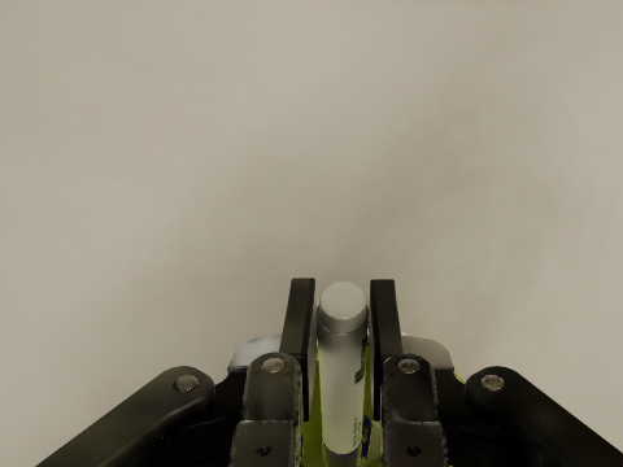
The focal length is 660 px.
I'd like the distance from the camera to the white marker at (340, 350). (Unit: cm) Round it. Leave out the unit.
18
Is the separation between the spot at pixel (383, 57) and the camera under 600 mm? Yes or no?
yes
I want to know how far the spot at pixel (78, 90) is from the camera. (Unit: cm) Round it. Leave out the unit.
34
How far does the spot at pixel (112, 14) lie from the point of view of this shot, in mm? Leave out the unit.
338
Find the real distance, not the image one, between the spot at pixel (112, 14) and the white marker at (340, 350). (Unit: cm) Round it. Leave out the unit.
24
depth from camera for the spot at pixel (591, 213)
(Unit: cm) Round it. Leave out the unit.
32
